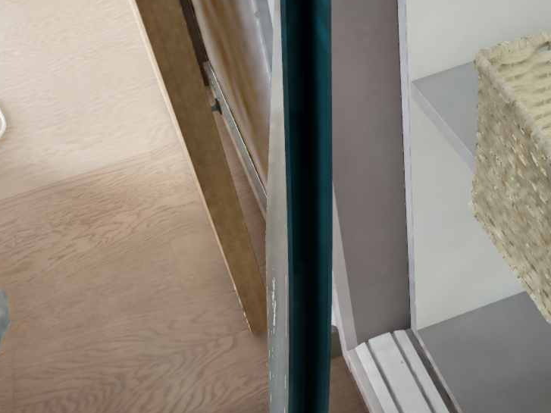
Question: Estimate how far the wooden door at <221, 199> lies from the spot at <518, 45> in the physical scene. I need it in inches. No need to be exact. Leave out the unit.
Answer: 19

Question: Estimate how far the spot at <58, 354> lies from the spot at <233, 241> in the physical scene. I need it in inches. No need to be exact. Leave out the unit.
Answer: 17

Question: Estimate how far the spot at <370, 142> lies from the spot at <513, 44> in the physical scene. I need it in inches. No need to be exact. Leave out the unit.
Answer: 11

